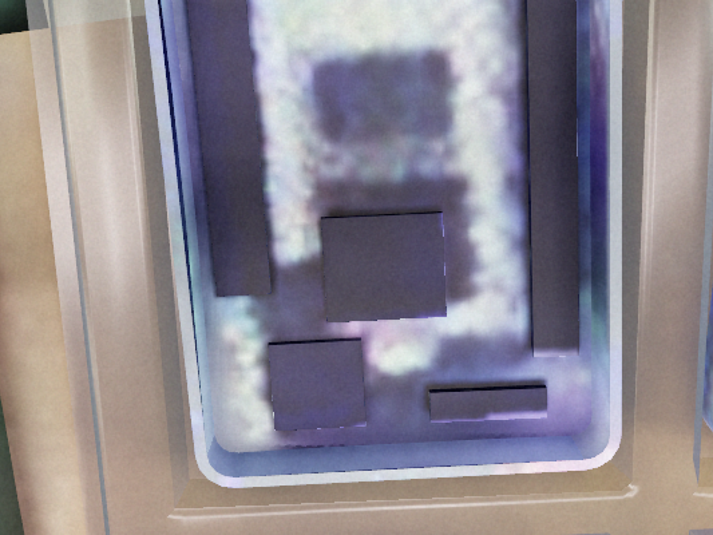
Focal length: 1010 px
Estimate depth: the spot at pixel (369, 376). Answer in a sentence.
The z-distance from the camera to the spot at pixel (369, 376) is 157 millimetres.
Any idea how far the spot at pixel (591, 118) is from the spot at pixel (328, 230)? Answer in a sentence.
The distance of the spot at pixel (591, 118) from the spot at pixel (328, 230) is about 42 millimetres.
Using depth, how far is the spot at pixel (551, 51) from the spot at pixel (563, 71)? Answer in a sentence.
The distance separating the spot at pixel (551, 51) and the spot at pixel (563, 71) is roughly 3 millimetres.
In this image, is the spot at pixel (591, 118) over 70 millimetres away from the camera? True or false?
true
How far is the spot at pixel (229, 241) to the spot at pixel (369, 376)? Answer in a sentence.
The spot at pixel (229, 241) and the spot at pixel (369, 376) sit about 31 millimetres from each other.
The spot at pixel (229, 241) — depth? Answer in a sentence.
From where the picture was taken, the spot at pixel (229, 241) is about 150 millimetres away.
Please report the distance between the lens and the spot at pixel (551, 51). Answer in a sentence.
The camera sees the spot at pixel (551, 51) at a depth of 144 millimetres.
